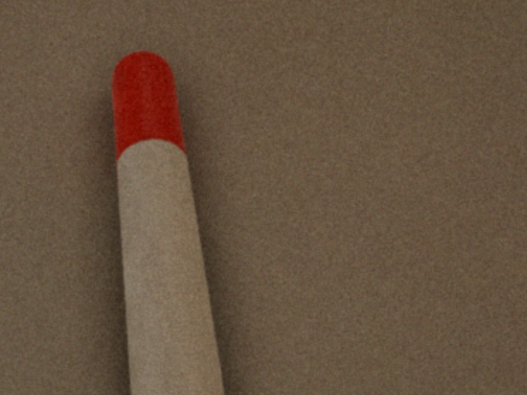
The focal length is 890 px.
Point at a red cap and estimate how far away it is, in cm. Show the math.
Pixel: (135, 95)
Edges: (113, 109), (176, 100)
Size in the image = sqrt((176 - 113)^2 + (109 - 100)^2) = 64 px
Physical size ≈ 1.0 cm
Distance = focal length * physical size / size in the image = 890 * 1.0 / 64 = 13.9 cm
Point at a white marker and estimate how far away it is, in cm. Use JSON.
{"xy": [160, 350], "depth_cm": 10.7}
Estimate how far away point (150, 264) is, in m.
0.116
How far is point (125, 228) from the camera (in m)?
0.123
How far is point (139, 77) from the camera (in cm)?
14.1
